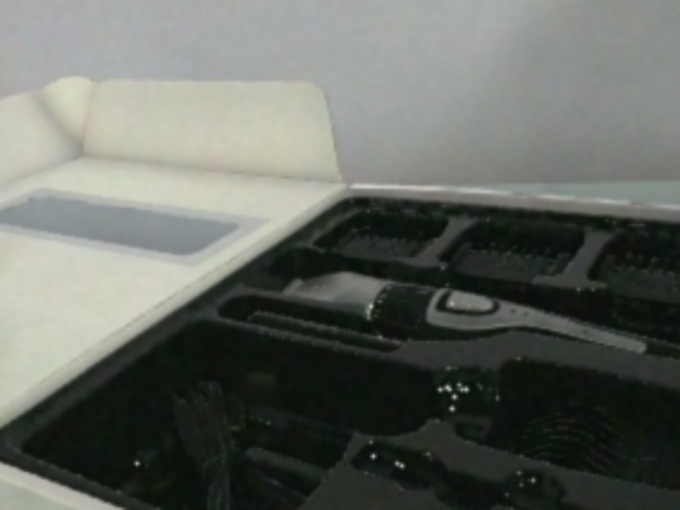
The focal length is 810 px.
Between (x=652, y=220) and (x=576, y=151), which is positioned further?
(x=576, y=151)

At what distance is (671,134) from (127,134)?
38.9 cm

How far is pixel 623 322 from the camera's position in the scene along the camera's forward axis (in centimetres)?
33.1

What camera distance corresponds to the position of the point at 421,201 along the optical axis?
42.7 centimetres

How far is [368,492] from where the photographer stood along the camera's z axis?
22.3 cm

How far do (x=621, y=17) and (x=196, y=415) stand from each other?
45.5 cm

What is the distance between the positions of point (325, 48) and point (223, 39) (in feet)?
0.279

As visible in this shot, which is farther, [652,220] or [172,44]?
[172,44]

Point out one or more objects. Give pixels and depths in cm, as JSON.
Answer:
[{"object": "comb attachment", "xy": [631, 282], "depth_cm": 34.7}, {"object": "white cardboard box", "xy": [156, 189], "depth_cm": 46.4}, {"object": "black coiled cable", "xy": [223, 451], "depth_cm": 27.4}]

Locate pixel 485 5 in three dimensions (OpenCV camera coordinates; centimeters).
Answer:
(10.3, -18.3, 61.2)

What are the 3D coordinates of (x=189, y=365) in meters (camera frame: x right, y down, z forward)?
(-0.061, 0.044, 0.322)

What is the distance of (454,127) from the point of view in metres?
0.651

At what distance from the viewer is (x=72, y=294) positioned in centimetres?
33.4

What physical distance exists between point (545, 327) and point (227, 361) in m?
0.119

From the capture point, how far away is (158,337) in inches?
12.20

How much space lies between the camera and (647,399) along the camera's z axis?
26.9 centimetres

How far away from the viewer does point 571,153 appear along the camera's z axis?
64.5 cm
